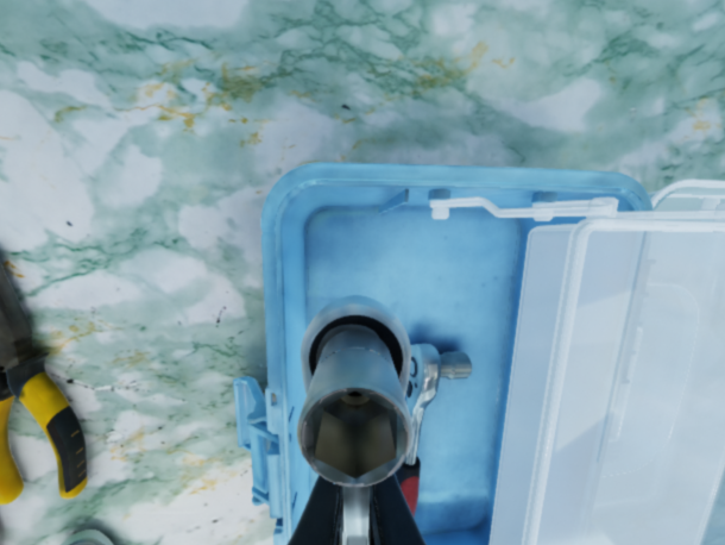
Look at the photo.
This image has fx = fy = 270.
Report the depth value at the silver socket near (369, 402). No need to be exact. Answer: Approximately 0.05 metres.
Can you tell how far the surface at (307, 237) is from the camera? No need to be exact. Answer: Approximately 0.17 metres.
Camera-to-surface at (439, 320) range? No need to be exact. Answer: Approximately 0.18 metres.
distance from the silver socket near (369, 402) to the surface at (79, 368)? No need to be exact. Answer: Approximately 0.22 metres.
